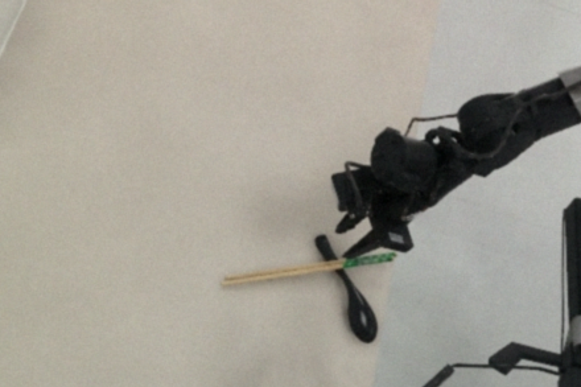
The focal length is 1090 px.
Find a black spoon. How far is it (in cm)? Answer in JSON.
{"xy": [366, 326], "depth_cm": 142.3}
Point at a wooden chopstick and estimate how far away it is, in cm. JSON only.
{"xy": [380, 256], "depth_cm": 147.4}
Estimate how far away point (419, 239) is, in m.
2.56
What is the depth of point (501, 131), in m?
1.24
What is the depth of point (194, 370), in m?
1.34
